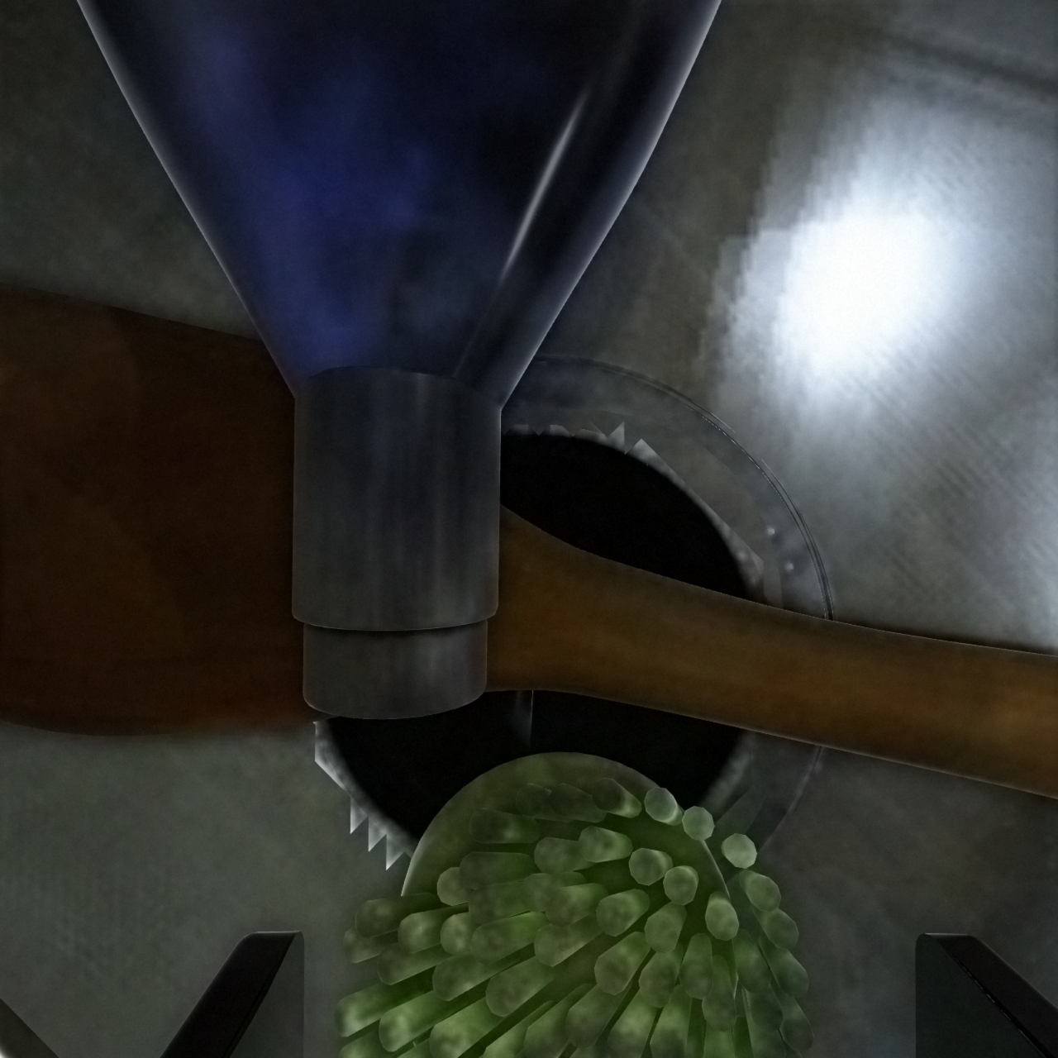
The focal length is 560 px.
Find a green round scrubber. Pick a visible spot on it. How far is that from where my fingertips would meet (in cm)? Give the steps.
Where the fingertips would meet: at (598, 942), depth ≈ 8.4 cm
Green round scrubber: at (507, 885), depth ≈ 7.4 cm
Forward = object depth - fingertip depth = 7.4 - 8.4 = -1.0 cm
Right of the fingertips ≈ -1.3 cm
Down from the fingertips ≈ -1.5 cm
Straight-line distance = √(forward² + right² + down²) = √((-1.0)² + (-1.3)² + (-1.5)²) = 2.2 cm
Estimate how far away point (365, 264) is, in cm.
6.5
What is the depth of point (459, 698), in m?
0.07
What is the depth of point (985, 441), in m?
0.11
